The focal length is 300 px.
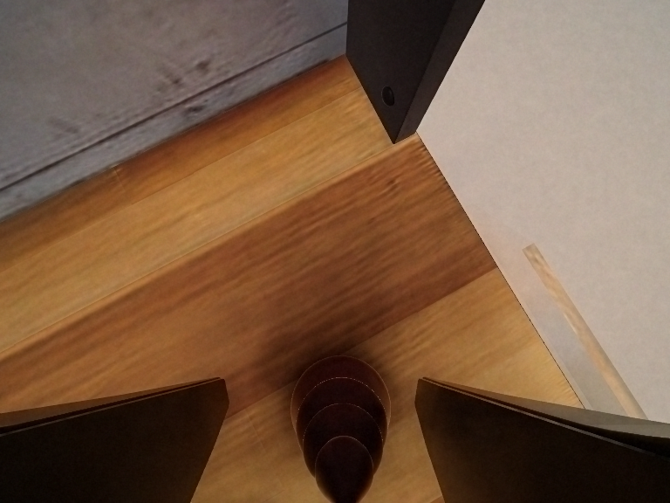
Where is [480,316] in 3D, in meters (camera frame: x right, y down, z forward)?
(0.055, 0.025, 0.112)

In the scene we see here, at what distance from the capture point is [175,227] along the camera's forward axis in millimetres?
116

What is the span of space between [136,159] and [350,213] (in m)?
0.089

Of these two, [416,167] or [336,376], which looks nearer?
[336,376]

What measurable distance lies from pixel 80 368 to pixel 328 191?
11.4cm

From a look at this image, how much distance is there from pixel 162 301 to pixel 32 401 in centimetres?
5.8

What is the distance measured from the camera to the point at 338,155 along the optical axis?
12.0cm

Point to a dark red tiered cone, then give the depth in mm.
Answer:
(340, 448), 66 mm

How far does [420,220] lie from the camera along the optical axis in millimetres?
117

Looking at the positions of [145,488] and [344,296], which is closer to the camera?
[145,488]

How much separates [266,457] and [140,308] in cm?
7.2

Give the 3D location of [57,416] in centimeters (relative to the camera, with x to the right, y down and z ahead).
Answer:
(-3.7, 2.2, 3.9)

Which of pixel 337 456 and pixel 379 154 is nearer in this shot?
pixel 337 456

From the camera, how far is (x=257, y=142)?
120mm

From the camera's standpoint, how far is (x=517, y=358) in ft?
0.363

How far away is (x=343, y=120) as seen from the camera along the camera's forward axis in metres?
0.121

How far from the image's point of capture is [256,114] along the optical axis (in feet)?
0.399

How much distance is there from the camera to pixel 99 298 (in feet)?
0.371
